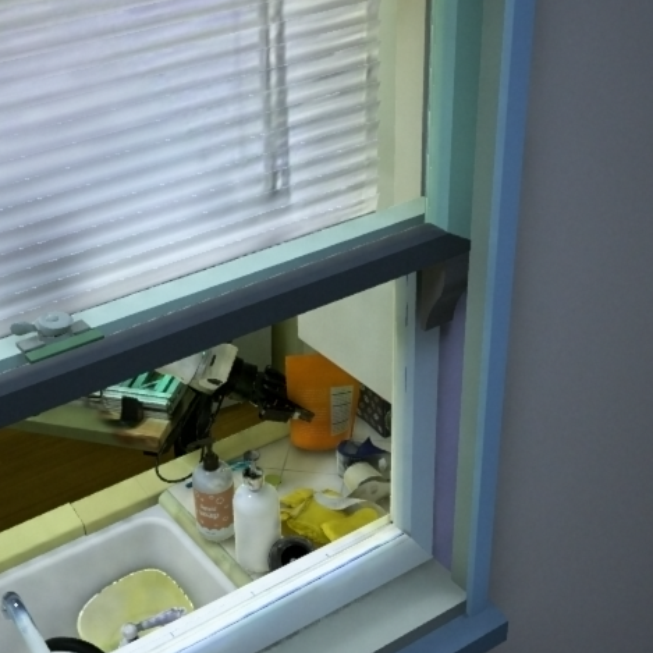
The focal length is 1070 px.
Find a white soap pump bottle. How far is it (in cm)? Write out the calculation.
Position in the image: (252, 518)
Endpoints: (233, 528), (281, 525)
Apparent span = sqrt((281 - 233)^2 + (528 - 525)^2) = 48 px
Real span ≈ 7.3 cm
Depth = focal length * real span / apparent span = 1070 * 7.3 / 48 = 162.7 cm
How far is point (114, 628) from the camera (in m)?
1.82
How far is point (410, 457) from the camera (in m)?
1.20
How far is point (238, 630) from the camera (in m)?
1.16
